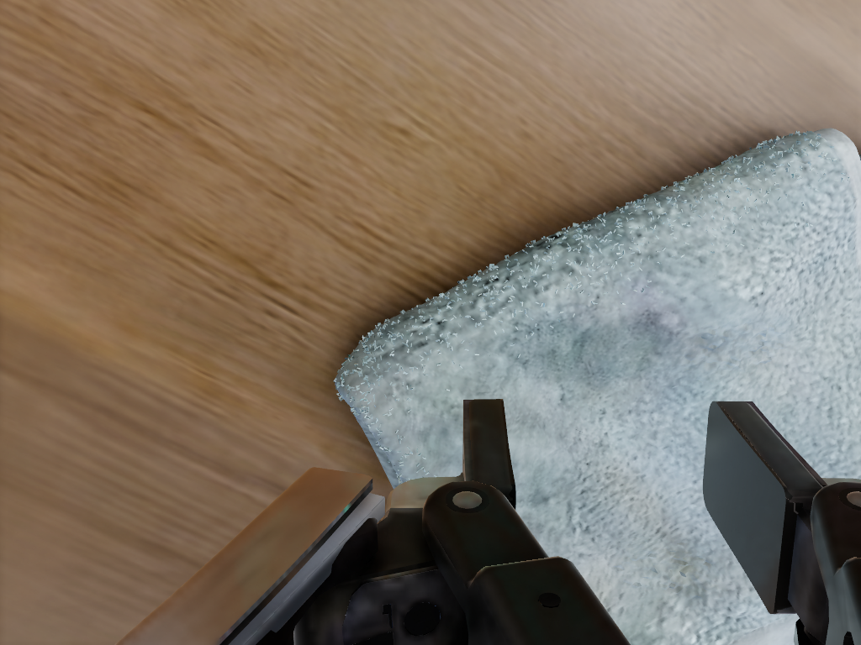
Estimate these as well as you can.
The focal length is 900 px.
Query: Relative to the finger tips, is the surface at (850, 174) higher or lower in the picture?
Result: Higher
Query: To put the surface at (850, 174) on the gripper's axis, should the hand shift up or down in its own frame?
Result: Up
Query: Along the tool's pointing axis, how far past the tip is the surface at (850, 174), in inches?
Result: 3.8 in
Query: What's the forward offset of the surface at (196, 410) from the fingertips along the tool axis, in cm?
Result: 9.1 cm
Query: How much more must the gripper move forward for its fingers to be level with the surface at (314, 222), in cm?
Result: 9.9 cm
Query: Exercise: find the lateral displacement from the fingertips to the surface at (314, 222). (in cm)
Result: Left by 6.7 cm
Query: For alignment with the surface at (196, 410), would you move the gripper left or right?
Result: Left
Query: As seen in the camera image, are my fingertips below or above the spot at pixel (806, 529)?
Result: Above
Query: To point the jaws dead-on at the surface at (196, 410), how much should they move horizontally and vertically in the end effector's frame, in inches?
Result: Left by 4.1 in, down by 1.3 in
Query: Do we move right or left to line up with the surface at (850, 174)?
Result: Right
